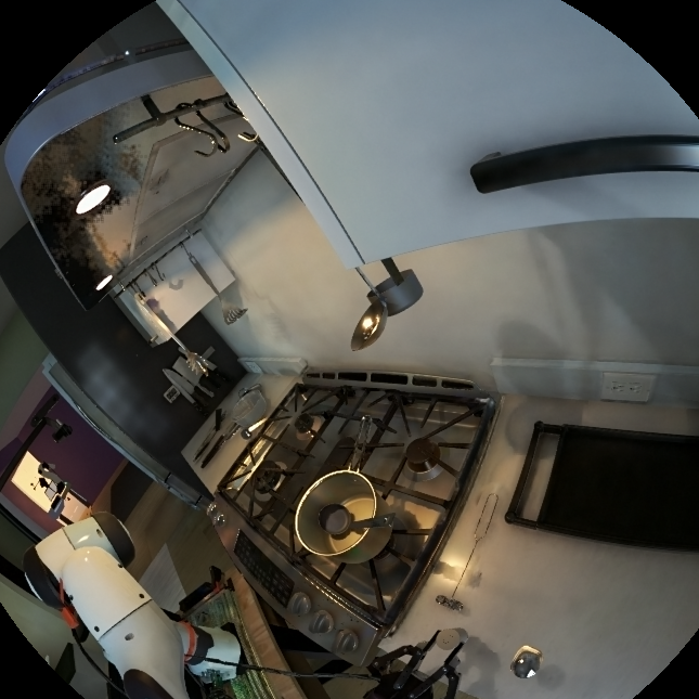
| the metal pot at (350, 542) depth (from camera) (cm) | 49.1 |
| the black tray at (642, 490) camera distance (cm) | 26.9 |
| the spot at pixel (611, 415) depth value (cm) | 42.2 |
| the spot at pixel (411, 476) z-depth (cm) | 63.2 |
| farther one between the spot at pixel (466, 312) and the spot at pixel (490, 229) | spot at pixel (466, 312) |
| the spot at pixel (358, 295) camera range (cm) | 74.0 |
| measured depth of the spot at pixel (526, 605) (cm) | 27.1 |
| d(the metal pot at (350, 542), the black tray at (642, 490)) (cm) | 56.2 |
